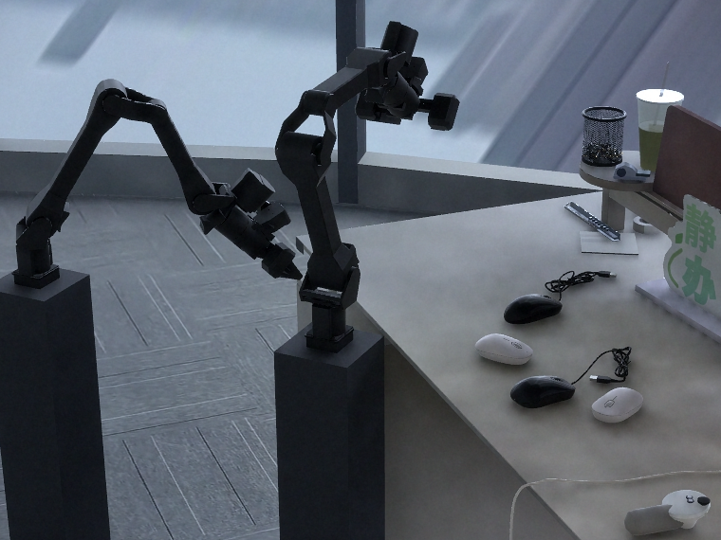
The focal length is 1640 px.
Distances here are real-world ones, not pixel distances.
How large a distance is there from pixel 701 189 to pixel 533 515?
0.784 metres

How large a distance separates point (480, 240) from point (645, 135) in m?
0.382

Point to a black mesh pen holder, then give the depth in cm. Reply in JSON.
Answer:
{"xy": [606, 156], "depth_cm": 317.4}

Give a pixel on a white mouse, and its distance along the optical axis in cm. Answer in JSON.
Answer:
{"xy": [620, 401], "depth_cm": 254.5}

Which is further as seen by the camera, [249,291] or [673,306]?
[249,291]

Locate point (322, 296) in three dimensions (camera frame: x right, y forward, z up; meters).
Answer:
(-0.064, 2.746, -0.044)

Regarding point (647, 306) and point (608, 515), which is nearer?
point (608, 515)

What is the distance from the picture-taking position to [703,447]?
245.9 cm

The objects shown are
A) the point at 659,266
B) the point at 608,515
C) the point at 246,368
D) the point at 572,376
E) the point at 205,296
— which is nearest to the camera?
the point at 608,515

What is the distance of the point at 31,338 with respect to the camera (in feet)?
9.943

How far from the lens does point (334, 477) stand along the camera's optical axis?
281.8 centimetres

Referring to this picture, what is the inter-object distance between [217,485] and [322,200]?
1.361m

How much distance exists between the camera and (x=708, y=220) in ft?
9.288

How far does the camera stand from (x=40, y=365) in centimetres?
304.5

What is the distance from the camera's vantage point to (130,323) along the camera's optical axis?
467.2cm

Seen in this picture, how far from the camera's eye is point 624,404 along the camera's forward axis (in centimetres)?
254.1

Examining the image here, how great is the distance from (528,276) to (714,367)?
1.551ft

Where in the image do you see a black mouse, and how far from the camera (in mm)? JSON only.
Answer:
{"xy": [526, 304], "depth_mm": 2868}

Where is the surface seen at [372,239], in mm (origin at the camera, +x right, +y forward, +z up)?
(23, 3245, 61)

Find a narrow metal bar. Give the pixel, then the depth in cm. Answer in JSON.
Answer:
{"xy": [593, 220], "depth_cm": 329.5}

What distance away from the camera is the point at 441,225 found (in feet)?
10.852
